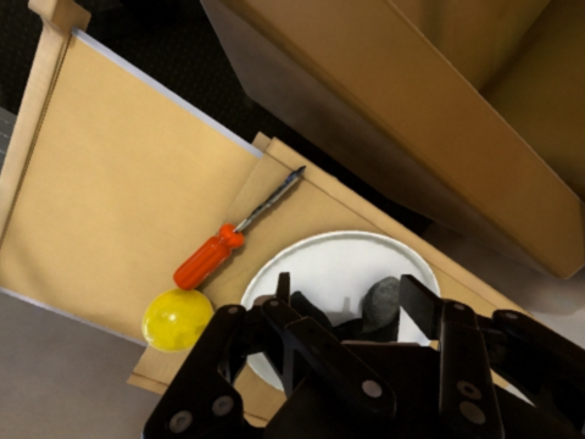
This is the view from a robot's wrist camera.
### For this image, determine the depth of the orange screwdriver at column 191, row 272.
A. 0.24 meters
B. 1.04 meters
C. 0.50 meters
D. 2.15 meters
A.

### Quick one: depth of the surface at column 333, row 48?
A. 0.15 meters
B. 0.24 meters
B.

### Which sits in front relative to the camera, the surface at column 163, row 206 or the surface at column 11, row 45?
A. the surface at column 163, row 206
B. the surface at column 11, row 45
A.

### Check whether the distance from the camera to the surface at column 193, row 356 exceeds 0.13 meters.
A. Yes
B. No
B.

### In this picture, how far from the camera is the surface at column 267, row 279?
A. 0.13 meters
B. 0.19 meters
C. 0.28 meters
C.

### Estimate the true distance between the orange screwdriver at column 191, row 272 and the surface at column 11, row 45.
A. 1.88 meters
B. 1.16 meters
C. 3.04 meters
B.

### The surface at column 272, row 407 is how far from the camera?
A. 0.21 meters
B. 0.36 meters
B.

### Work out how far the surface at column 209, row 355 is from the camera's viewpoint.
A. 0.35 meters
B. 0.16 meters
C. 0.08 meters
C.

